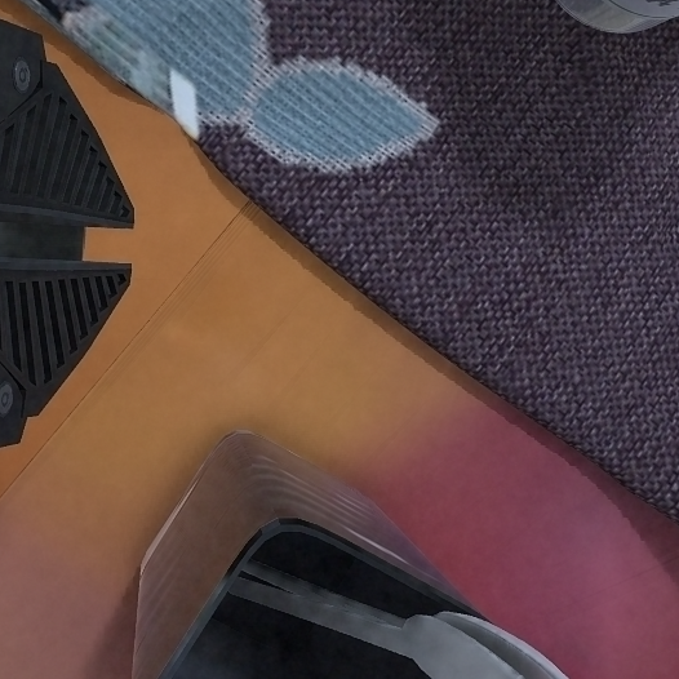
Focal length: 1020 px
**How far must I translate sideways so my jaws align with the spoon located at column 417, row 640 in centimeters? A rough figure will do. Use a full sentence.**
Compared with the fingertips, the spoon located at column 417, row 640 sits off to the side by 7 centimeters right.

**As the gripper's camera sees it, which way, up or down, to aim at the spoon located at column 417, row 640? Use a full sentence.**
To line up on the spoon located at column 417, row 640, the camera view shows the gripper should go down.

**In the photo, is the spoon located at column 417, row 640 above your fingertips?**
No.

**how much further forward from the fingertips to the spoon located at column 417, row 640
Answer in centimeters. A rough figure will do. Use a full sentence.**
The fingertips would draw even with the spoon located at column 417, row 640 after a forward move of 3 centimeters.

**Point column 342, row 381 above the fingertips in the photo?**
No.

